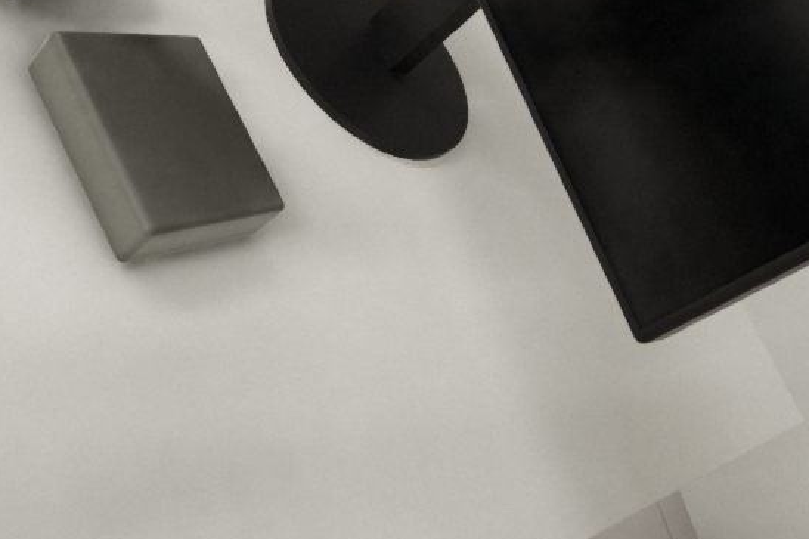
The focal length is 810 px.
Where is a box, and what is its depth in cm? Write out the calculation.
Pixel: (207, 172)
Opposite edges: (106, 32), (206, 245)
Apparent span = √((206 − 106)² + (245 − 32)²) = 235 px
Physical span ≈ 12.5 cm
Depth = focal length × physical span / apparent span = 810 × 12.5 / 235 = 43.1 cm
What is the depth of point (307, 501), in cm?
41.9
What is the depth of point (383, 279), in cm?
54.4
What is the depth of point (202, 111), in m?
0.455
